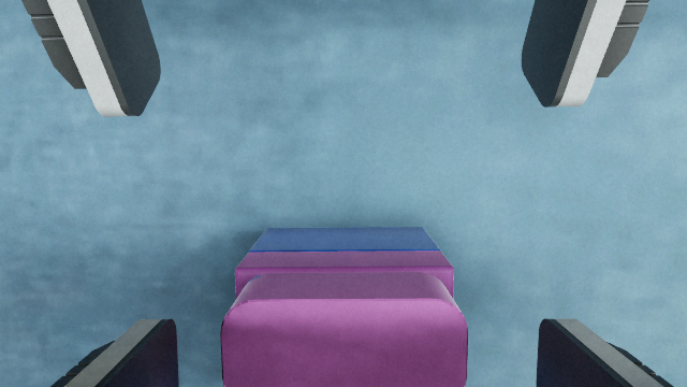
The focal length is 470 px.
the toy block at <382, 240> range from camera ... 16.4 cm
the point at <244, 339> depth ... 11.2 cm
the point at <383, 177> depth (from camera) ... 18.4 cm
